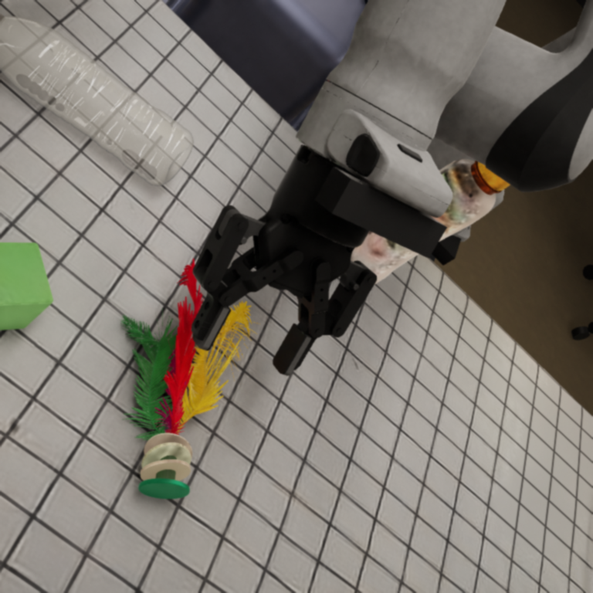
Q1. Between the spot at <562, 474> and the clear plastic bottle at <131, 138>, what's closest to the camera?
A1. clear plastic bottle at <131, 138>

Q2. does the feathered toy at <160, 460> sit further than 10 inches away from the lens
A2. Yes

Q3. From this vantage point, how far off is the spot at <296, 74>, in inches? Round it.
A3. 45

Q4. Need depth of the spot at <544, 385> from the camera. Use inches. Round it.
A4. 44

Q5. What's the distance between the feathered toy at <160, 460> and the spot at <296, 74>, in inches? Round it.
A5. 26

